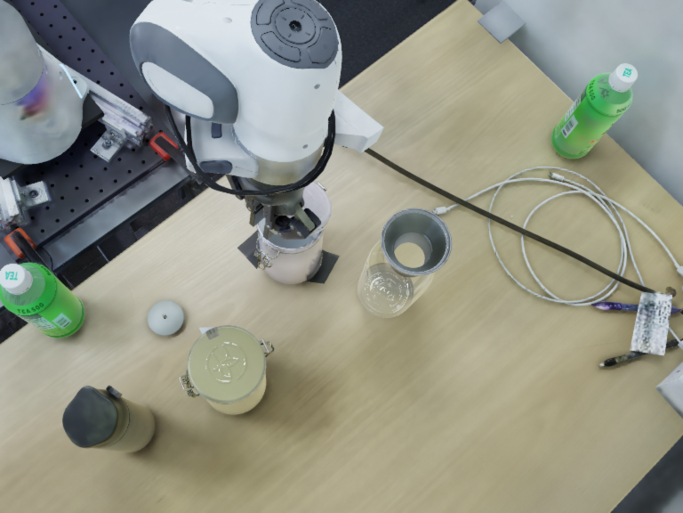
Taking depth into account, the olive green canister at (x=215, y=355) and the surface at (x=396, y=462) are 12.4 inches apart.
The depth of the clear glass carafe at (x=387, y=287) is 36.2 inches.
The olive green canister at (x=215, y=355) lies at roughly 34.3 inches from the camera.
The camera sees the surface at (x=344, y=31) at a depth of 82.5 inches.
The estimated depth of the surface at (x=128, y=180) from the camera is 43.6 inches.
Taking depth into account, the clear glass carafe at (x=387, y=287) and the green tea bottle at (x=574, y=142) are 16.7 inches apart.
